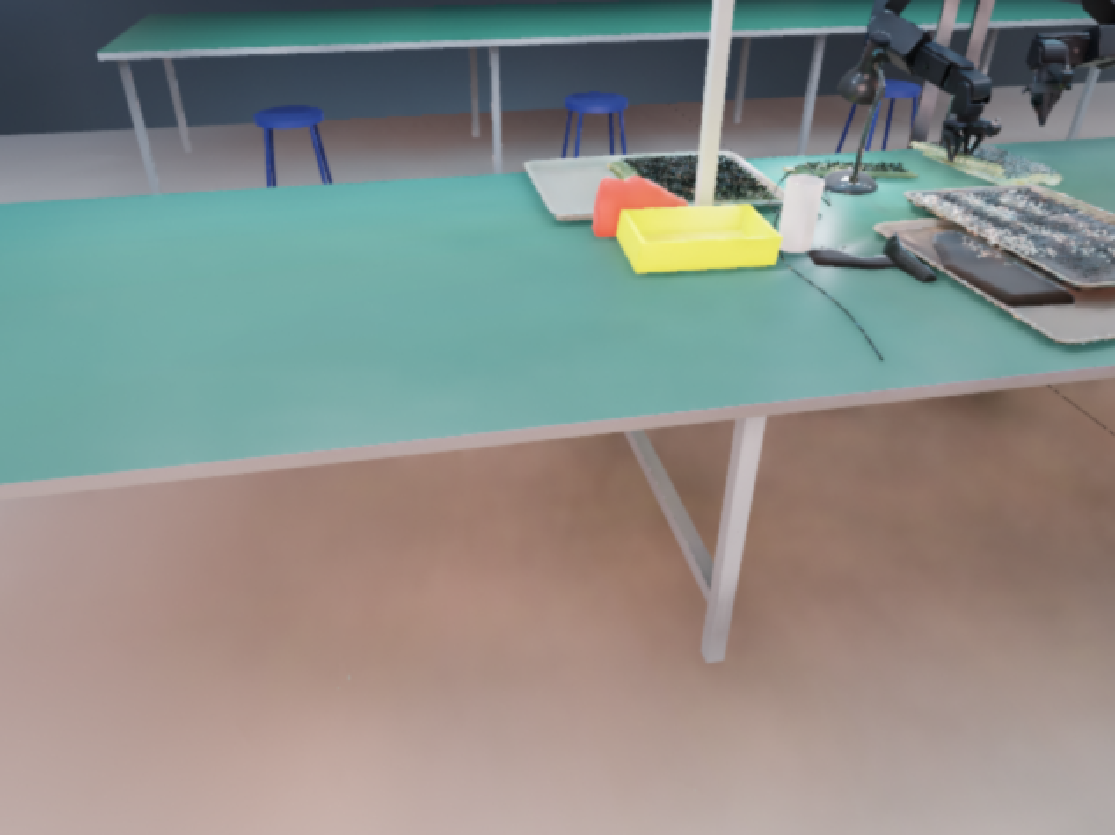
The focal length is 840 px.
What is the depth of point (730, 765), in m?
1.605
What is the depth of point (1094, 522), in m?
2.194
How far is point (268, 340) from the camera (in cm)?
147.7
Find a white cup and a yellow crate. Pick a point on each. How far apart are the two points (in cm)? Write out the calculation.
White cup: at (801, 224), depth ≈ 175.8 cm
Yellow crate: at (683, 252), depth ≈ 170.3 cm
Difference in the image plane ≈ 26.6 cm
Depth difference = 175.8 - 170.3 = 5.5 cm
Distance = sqrt(difference in the image plane^2 + depth difference^2) = sqrt(26.6^2 + 5.5^2) = 27.2 cm
